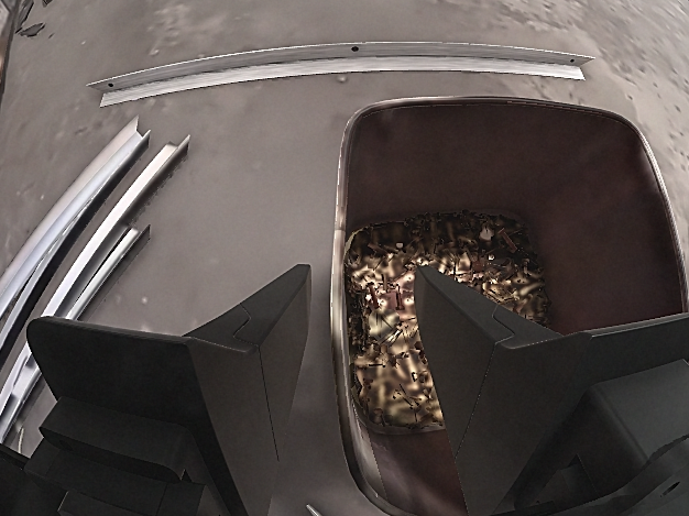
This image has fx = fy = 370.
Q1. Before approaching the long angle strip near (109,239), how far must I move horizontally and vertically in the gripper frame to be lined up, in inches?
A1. Left by 7.1 inches, down by 1.5 inches

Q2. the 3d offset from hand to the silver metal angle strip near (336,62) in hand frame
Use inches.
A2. Left by 0.5 inches, up by 3.2 inches, forward by 9.0 inches

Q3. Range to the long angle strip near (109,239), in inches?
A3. Around 9.3 inches

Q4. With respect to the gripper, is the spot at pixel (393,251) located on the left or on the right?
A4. Right

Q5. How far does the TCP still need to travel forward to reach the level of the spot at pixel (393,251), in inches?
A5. Around 2.8 inches

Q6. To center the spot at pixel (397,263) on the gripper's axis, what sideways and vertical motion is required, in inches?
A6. Right by 0.8 inches, down by 1.1 inches

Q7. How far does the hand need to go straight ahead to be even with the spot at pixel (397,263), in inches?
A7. Around 2.7 inches

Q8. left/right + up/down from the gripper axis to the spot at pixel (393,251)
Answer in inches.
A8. Right by 0.8 inches, down by 0.9 inches

